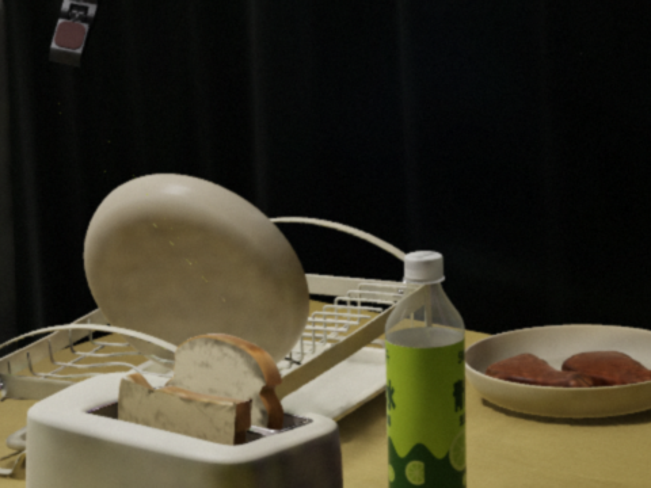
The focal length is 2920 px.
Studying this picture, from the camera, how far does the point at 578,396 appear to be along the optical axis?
2558 millimetres

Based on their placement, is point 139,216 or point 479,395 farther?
point 479,395

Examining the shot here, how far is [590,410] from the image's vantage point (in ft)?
8.419

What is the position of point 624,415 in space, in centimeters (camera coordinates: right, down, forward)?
(26.7, 15.3, 259.5)

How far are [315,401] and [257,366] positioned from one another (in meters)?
0.573

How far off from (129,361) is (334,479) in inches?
31.94

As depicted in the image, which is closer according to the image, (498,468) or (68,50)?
(498,468)

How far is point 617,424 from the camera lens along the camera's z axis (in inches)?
101.11

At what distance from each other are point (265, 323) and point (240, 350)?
0.462 metres

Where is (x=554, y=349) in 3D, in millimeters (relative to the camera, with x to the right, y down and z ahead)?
(216, 100, 2758)

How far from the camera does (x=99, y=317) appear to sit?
8.746ft

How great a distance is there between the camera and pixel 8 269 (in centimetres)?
363.6

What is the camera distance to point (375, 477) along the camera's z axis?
8.018ft

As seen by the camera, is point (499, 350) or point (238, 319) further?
point (499, 350)

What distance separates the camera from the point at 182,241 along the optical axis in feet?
8.217

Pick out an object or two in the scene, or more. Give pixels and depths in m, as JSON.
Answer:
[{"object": "white dish rack", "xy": [3, 378], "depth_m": 2.466}, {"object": "drink bottle", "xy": [434, 344], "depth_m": 2.292}]

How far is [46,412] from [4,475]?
41.5 cm

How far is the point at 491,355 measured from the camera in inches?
107.34
